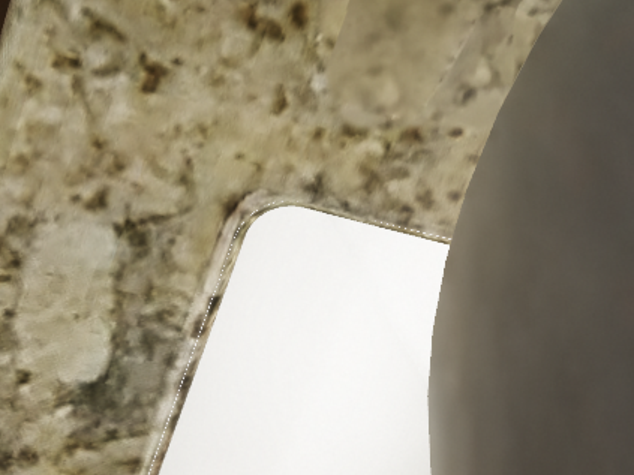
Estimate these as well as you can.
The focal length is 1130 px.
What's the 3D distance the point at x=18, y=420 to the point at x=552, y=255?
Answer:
approx. 0.332 metres
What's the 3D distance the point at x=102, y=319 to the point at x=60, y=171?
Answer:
approx. 0.055 metres
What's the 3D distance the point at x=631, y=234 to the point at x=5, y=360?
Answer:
approx. 0.335 metres
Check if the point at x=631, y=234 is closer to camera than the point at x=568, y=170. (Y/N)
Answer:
Y
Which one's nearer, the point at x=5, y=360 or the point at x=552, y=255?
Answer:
the point at x=552, y=255
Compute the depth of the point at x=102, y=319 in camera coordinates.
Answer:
approx. 0.394 metres
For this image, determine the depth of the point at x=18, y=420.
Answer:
approx. 0.408 metres
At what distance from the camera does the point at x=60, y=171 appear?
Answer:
approx. 0.368 metres
